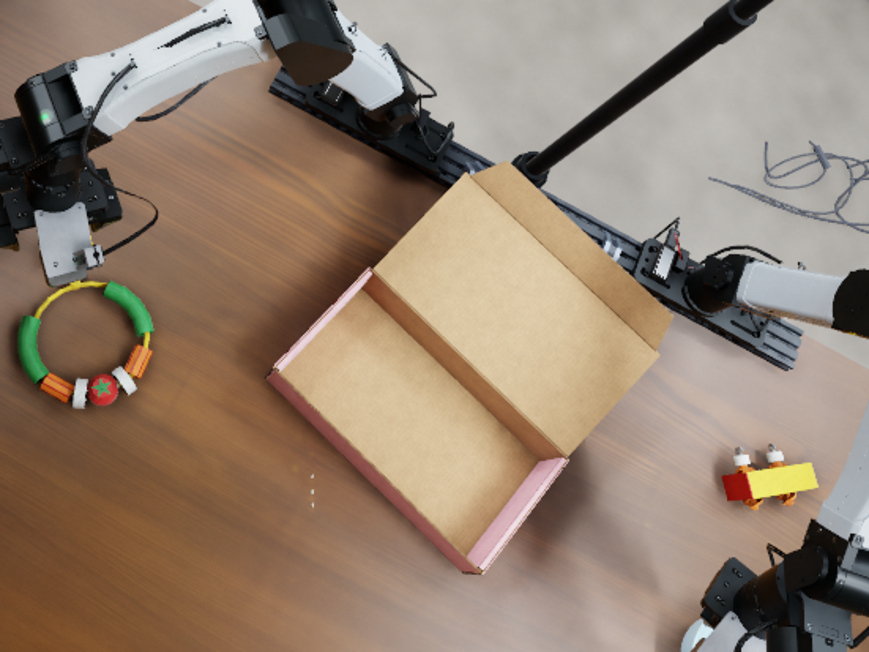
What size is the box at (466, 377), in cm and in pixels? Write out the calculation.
True size ≈ 38.7 cm
Endpoints: (368, 479), (597, 243)
Size in pixels = √((597 - 368)² + (479 - 243)²) = 329 px
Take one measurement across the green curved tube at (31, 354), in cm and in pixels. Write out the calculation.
True size ≈ 7.9 cm
Endpoints: (25, 316), (36, 383)
Size in pixels = √((36 - 25)² + (383 - 316)²) = 68 px
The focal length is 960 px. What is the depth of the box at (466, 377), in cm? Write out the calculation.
Distance from the camera = focal length · true size / size in pixels = 960 · 38.7 / 329 = 112.9 cm
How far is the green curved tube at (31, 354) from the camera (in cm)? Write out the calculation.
Distance from the camera = focal length · true size / size in pixels = 960 · 7.9 / 68 = 111.5 cm
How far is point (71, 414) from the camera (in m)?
1.100
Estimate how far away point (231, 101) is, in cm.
128.0
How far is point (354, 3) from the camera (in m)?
2.285
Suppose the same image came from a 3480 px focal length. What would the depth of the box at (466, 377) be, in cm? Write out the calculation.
Distance from the camera = focal length · true size / size in pixels = 3480 · 38.7 / 329 = 409.3 cm
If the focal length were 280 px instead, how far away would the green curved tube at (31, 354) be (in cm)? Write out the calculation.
Distance from the camera = focal length · true size / size in pixels = 280 · 7.9 / 68 = 32.5 cm
